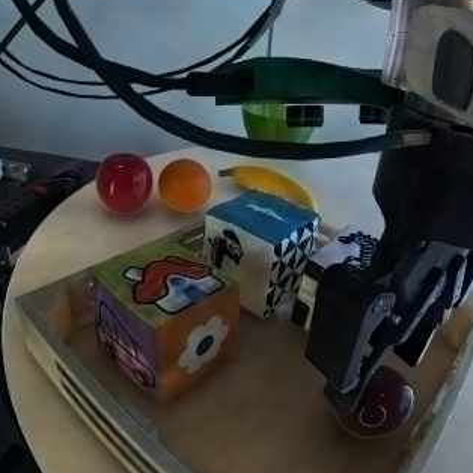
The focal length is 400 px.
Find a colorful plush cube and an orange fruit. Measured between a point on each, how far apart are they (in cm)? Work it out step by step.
Colorful plush cube: pixel (167, 318), depth ≈ 23.5 cm
Orange fruit: pixel (184, 176), depth ≈ 50.0 cm
Difference across the image ≈ 11.4 cm
Depth difference = 50.0 − 23.5 = 26.5 cm
Total distance = √(difference across the image² + depth difference²) = √(11.4² + 26.5²) = 28.8 cm
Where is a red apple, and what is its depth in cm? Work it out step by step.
Location: (130, 181)
Edges: (125, 153), (125, 213)
Apparent size = 213 − 153 = 60 px
Real size ≈ 7.8 cm
Distance from the camera = focal length × real size ÷ apparent size = 400 × 7.8 ÷ 60 = 52.0 cm
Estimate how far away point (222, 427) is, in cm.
25.1
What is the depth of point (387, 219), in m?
0.168
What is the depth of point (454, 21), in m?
0.100
